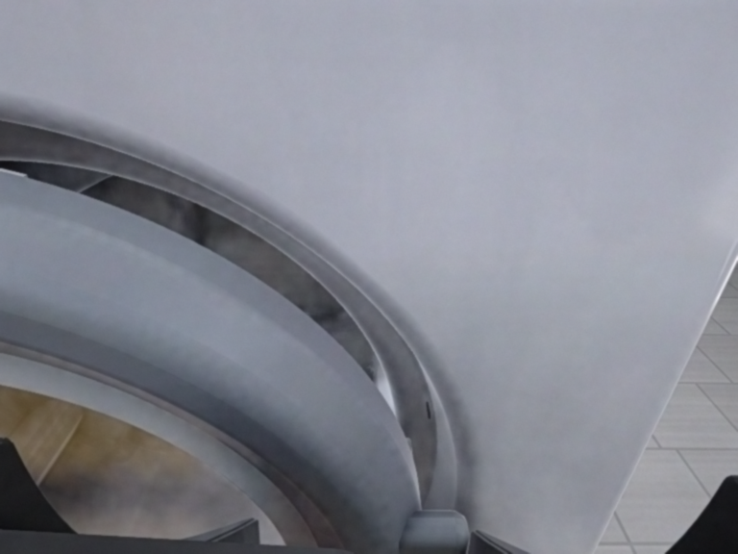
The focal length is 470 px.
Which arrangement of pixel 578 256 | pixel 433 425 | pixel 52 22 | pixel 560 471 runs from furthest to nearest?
pixel 433 425
pixel 560 471
pixel 578 256
pixel 52 22

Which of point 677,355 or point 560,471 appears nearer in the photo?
point 677,355

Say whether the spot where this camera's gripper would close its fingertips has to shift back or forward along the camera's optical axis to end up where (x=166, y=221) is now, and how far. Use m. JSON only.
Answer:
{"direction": "forward", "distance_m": 0.067}

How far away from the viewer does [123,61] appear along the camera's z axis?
0.084 meters

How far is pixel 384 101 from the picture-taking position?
88 mm

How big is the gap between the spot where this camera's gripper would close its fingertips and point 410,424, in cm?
3.9

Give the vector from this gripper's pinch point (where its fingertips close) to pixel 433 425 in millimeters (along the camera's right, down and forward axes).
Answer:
(24, -28, 20)

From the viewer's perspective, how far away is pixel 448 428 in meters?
0.144

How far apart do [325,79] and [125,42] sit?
3.5 centimetres

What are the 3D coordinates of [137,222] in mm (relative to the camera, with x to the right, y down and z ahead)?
(-46, -11, 95)

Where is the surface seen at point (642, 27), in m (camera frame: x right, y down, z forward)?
(0.048, -0.044, 0.083)

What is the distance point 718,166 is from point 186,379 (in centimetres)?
11.4

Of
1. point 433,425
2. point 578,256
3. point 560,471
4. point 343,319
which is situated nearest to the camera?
point 578,256

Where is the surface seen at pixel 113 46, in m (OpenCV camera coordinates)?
(-0.045, -0.040, 0.083)

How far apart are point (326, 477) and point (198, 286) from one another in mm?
50

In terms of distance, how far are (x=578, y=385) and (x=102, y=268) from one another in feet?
0.380

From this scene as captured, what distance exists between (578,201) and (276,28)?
69 mm

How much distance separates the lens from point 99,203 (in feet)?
0.308

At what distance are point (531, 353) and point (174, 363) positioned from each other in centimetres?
8.4

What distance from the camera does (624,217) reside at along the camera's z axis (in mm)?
101

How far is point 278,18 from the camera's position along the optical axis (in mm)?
81

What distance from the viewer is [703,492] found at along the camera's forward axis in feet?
4.493

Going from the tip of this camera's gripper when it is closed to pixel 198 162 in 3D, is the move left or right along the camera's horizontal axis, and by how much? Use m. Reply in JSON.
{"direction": "left", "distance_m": 0.032}

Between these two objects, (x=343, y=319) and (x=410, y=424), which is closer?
(x=410, y=424)

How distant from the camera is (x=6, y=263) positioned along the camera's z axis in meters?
0.079

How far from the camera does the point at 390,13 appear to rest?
81 mm

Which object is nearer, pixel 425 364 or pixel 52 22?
pixel 52 22
